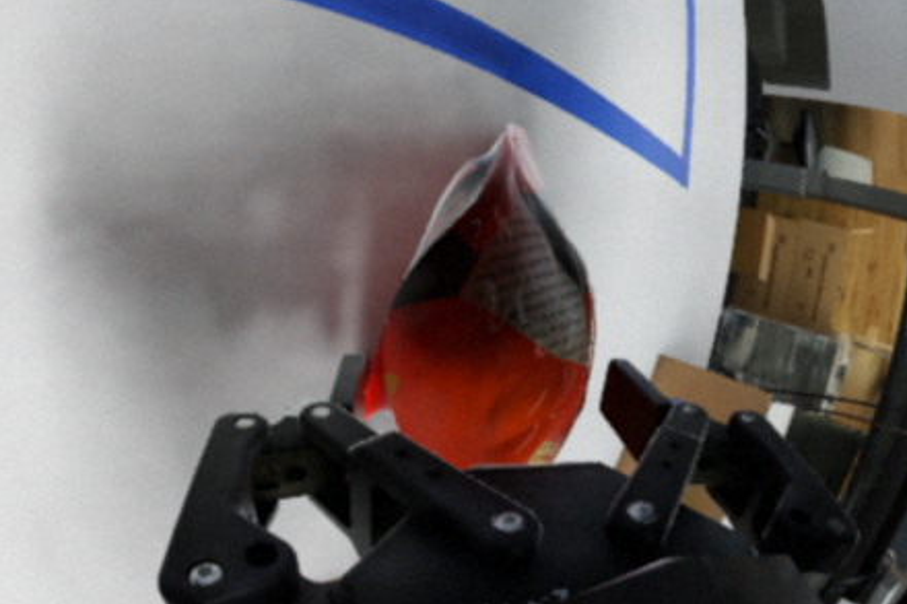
Operator: Where does pixel x=365, y=23 sit, left or right, with respect to the gripper?
A. right
B. left
Robot: B. left
Operator: I wonder which is closer to the gripper fingertips, pixel x=699, y=501 or pixel x=635, y=297.
A. pixel x=635, y=297
B. pixel x=699, y=501
Robot: A. pixel x=635, y=297
Operator: In the wrist camera's image, what's the vertical gap between pixel x=365, y=23 and the gripper's pointing direction?
A. down 128 mm
B. up 128 mm
Robot: B. up 128 mm
Operator: By how much should the gripper move forward to bring its tips level with pixel x=365, y=23?
A. 25 mm
B. 12 mm
Robot: A. 25 mm
